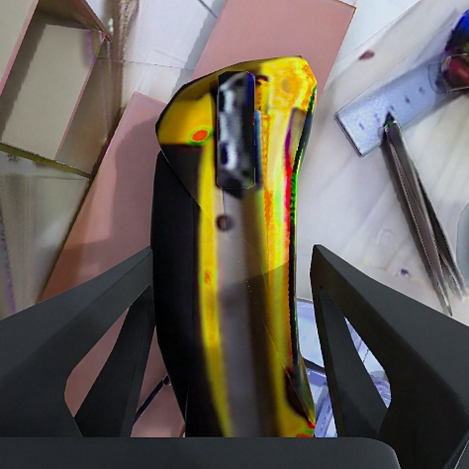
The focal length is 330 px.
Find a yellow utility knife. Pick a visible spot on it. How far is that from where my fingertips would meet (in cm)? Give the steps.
Where the fingertips would meet: at (236, 259), depth ~ 11.9 cm
Yellow utility knife: at (235, 236), depth ~ 10.4 cm
Forward = object depth - fingertip depth = 10.4 - 11.9 = -1.5 cm
Right of the fingertips ~ 0.0 cm
Down from the fingertips ~ -0.9 cm
Straight-line distance = sqrt(forward**2 + right**2 + down**2) = sqrt((-1.5)**2 + 0.0**2 + (-0.9)**2) = 1.7 cm
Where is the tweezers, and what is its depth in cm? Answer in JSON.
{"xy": [430, 238], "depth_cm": 18.7}
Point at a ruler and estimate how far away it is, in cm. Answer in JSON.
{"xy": [405, 83], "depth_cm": 19.4}
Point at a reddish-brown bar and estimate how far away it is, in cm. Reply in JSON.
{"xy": [461, 75], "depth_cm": 18.3}
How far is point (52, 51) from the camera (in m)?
0.19
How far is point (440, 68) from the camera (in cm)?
19.5
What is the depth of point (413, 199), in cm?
18.7
